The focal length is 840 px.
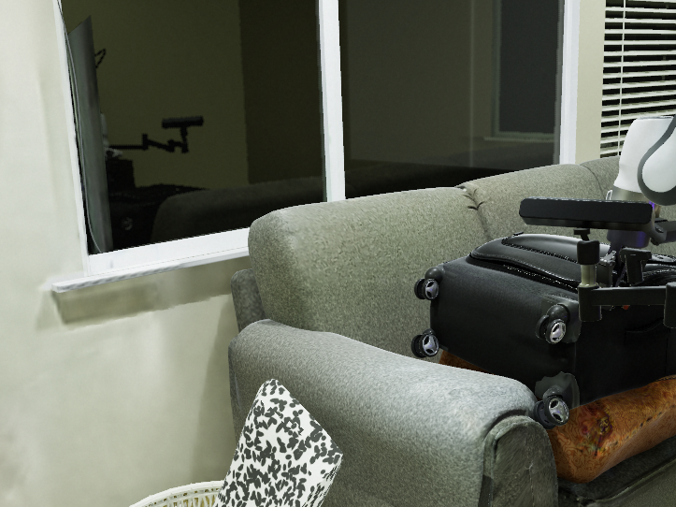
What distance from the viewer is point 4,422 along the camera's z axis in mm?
1860

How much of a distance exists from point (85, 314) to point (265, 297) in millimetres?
430

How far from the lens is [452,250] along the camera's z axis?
7.447 feet

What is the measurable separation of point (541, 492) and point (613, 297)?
0.556 m

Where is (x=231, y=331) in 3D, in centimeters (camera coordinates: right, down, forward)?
(-28.8, 21.1, 224.4)

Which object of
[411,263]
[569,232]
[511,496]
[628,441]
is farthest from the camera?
[569,232]

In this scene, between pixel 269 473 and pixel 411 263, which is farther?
pixel 411 263

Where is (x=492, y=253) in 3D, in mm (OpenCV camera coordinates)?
(321, 2, 1749)

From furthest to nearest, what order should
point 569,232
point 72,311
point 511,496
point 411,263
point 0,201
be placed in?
point 569,232 > point 411,263 > point 72,311 > point 0,201 > point 511,496

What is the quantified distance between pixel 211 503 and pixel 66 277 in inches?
25.17

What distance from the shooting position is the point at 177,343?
2136 millimetres

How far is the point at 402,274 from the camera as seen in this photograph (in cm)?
214.3

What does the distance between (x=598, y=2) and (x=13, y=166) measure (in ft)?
7.450

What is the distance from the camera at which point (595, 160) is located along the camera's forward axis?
2832 mm

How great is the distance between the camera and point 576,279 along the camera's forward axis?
159.1 cm

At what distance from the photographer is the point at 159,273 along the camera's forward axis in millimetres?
2078

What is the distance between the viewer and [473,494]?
148.7 cm

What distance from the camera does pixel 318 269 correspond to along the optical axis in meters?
1.995

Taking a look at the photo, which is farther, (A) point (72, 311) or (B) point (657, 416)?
(A) point (72, 311)

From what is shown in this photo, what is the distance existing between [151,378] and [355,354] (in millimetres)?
621

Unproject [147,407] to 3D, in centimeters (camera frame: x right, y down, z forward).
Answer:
(-48.4, 39.1, 210.0)

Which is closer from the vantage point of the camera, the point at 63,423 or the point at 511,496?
the point at 511,496

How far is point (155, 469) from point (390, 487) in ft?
2.490
